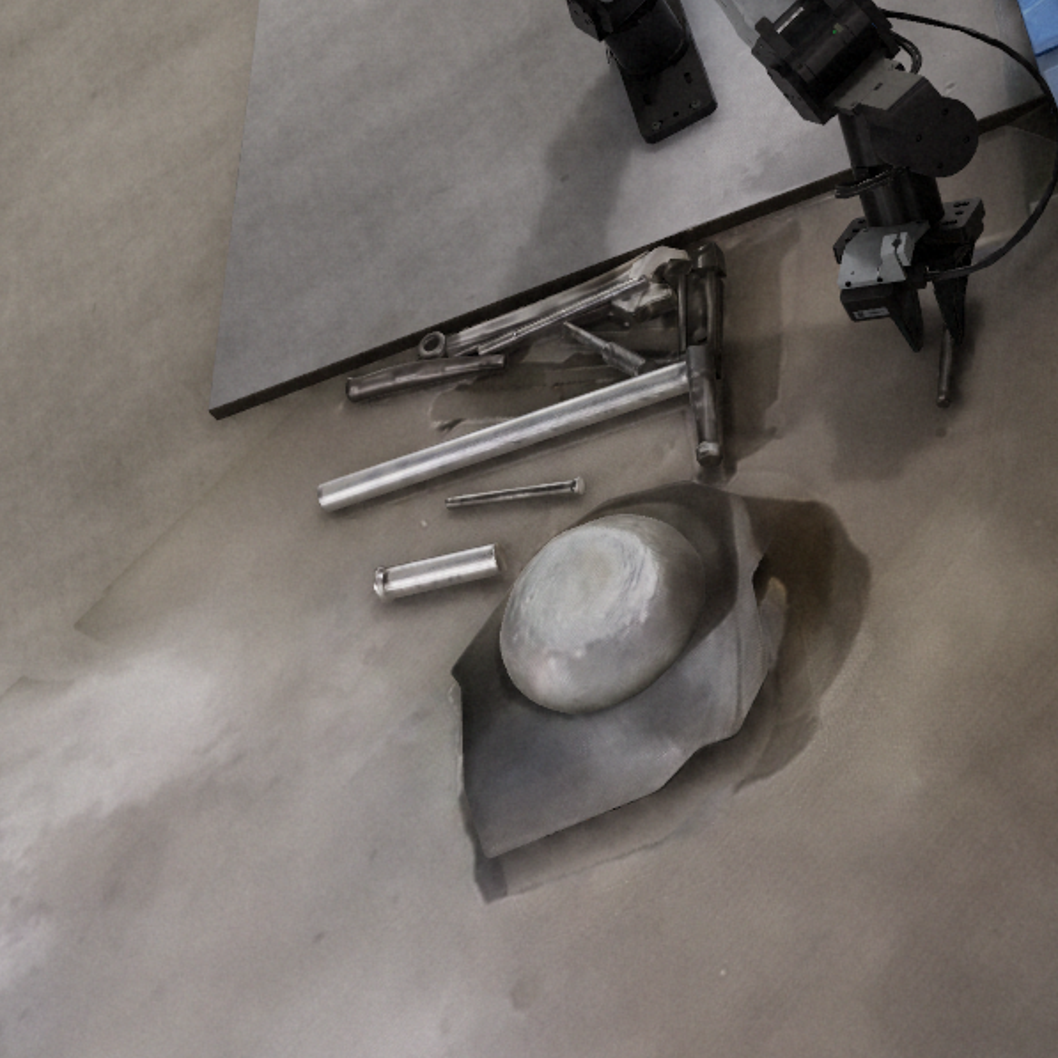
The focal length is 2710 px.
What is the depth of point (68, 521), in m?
2.47
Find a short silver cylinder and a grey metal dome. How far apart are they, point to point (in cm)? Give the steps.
Short silver cylinder: pixel (412, 578), depth ≈ 217.0 cm
Grey metal dome: pixel (647, 598), depth ≈ 198.5 cm
Offset in the image plane ≈ 16.9 cm
Depth offset = 217.0 - 198.5 = 18.5 cm
Straight-line distance = √(offset in the image plane² + depth offset²) = √(16.9² + 18.5²) = 25.1 cm
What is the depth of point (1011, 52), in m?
1.99
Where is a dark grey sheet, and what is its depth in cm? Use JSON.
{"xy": [557, 777], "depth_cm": 197.5}
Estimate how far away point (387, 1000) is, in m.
1.97
